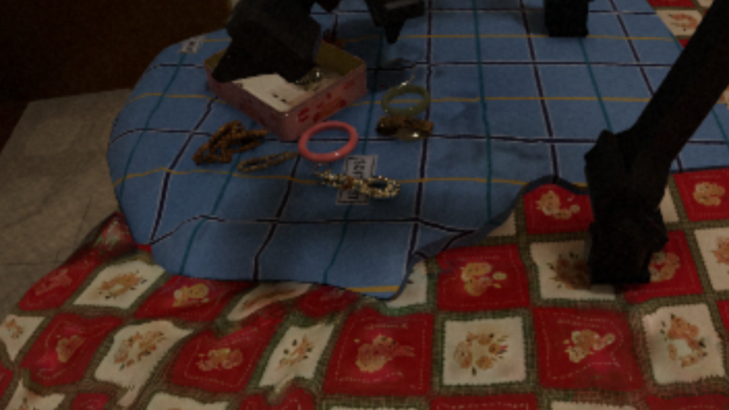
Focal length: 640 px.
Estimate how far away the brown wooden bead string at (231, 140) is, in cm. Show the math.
Real span ≈ 8.8 cm
Endpoints: (194, 162), (253, 128)
Span in pixels = sqrt((253 - 194)^2 + (162 - 128)^2) = 68 px
Distance = focal length * real span / span in pixels = 640 * 8.8 / 68 = 82.8 cm
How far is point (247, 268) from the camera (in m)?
0.682
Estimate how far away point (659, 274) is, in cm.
61.5
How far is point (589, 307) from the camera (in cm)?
59.6
